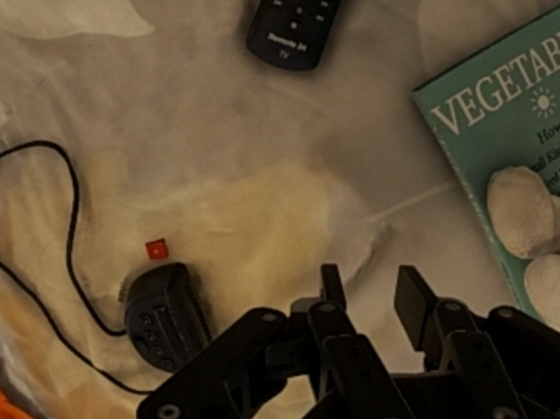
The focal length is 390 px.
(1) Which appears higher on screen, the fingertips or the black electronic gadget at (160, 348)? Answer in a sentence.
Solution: The fingertips are higher in the picture.
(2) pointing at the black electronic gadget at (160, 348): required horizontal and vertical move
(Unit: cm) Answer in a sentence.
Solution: Depth aside, aligning with the black electronic gadget at (160, 348) needs a move of 14.2 centimeters left and 10.7 centimeters down.
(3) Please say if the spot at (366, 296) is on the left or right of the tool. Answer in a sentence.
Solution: To center on the spot at (366, 296), the arm must translate right.
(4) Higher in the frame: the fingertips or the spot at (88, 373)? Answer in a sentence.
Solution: In the frame, the fingertips appear higher than the spot at (88, 373).
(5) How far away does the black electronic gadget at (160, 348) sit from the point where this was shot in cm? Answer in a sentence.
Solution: In camera coordinates, the black electronic gadget at (160, 348) has a depth of 29.5 centimeters.
